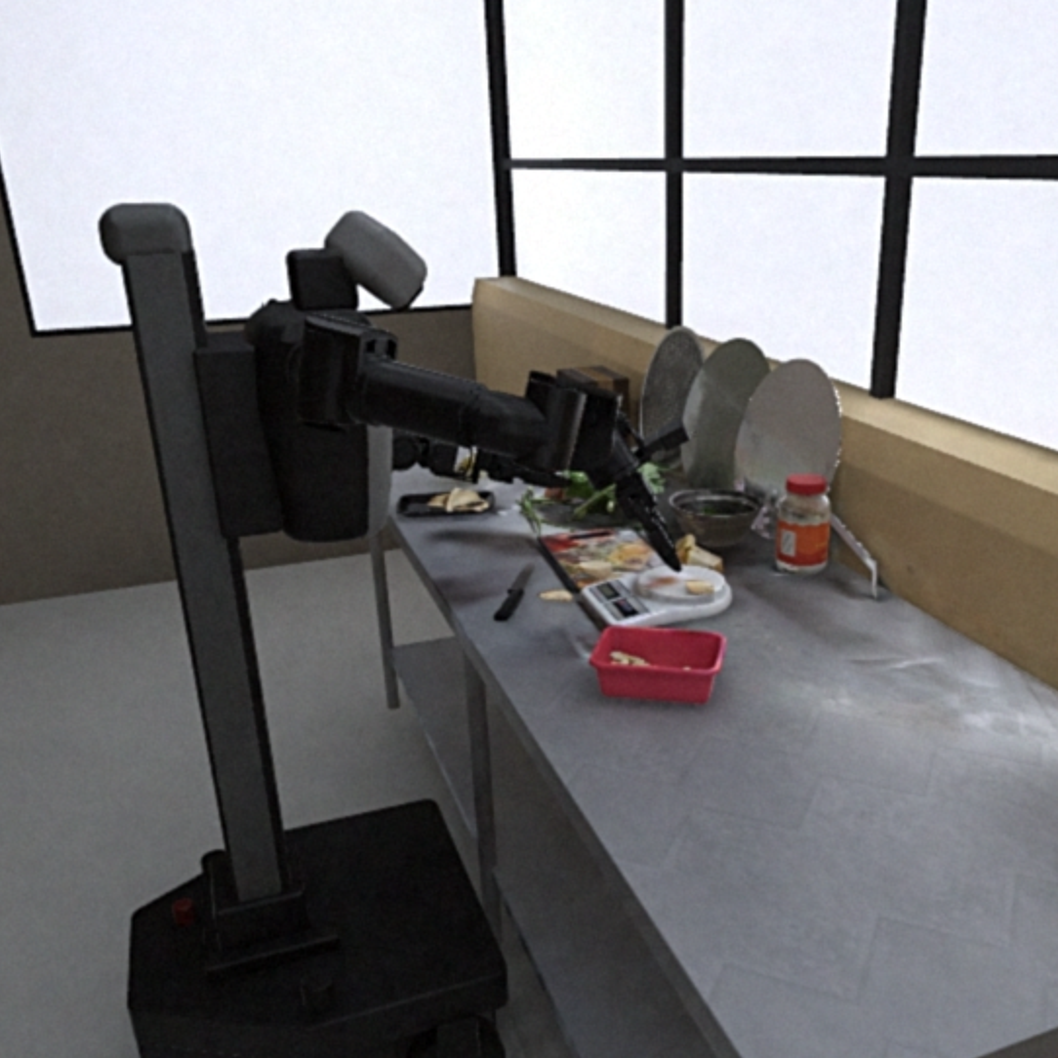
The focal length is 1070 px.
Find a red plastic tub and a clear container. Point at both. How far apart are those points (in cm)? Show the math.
Red plastic tub: at (709, 654), depth ≈ 159.5 cm
Clear container: at (803, 520), depth ≈ 191.9 cm
Difference across the image ≈ 29.3 cm
Depth difference = 191.9 - 159.5 = 32.4 cm
Total distance = sqrt(difference across the image^2 + depth difference^2) = sqrt(29.3^2 + 32.4^2) = 43.7 cm
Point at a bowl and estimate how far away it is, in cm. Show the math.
Location: (695, 500)
Opposite edges: (677, 517), (754, 517)
Size in pixels = 754 - 677 = 77 px
True size ≈ 15.1 cm
Distance from the camera = focal length * true size / size in pixels = 1070 * 15.1 / 77 = 209.8 cm
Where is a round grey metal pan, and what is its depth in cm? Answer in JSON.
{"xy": [715, 401], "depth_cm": 240.1}
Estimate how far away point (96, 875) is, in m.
2.51
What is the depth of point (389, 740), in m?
3.07
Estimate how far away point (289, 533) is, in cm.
162.7
